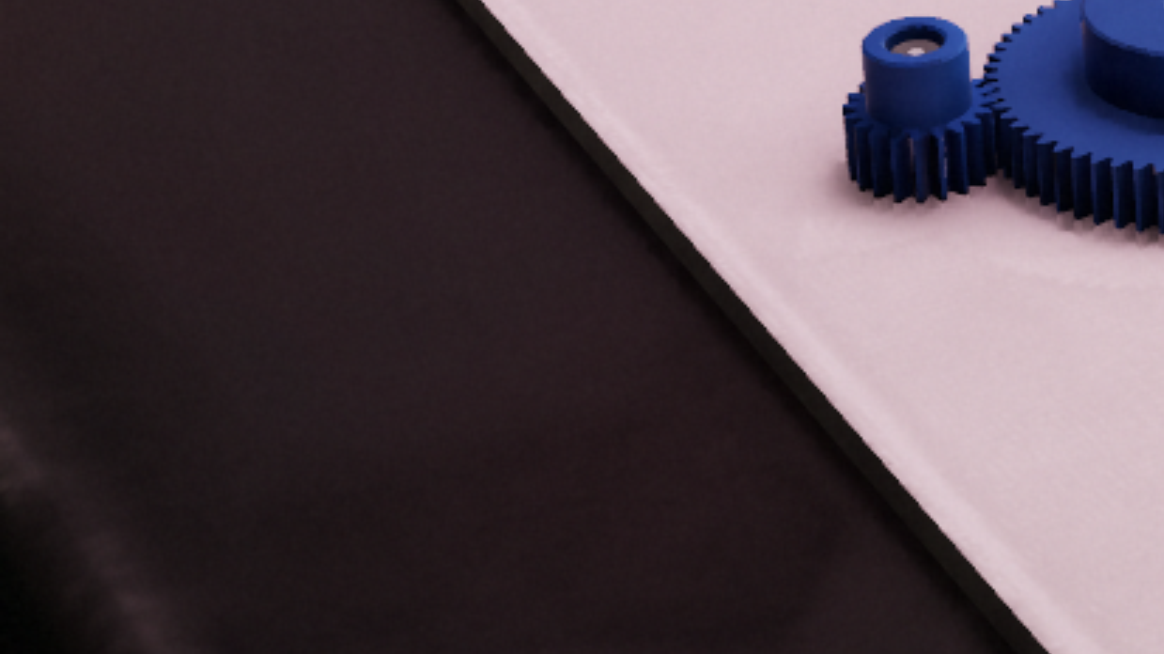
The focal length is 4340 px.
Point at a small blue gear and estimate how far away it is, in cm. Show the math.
Pixel: (897, 139)
Edges: (920, 17), (920, 202)
Apparent size = 202 − 17 = 185 px
True size ≈ 2.7 cm
Distance = focal length × true size / apparent size = 4340 × 2.7 / 185 = 63.3 cm
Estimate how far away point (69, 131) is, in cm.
65.5
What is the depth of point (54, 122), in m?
0.657
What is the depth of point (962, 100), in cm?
61.1
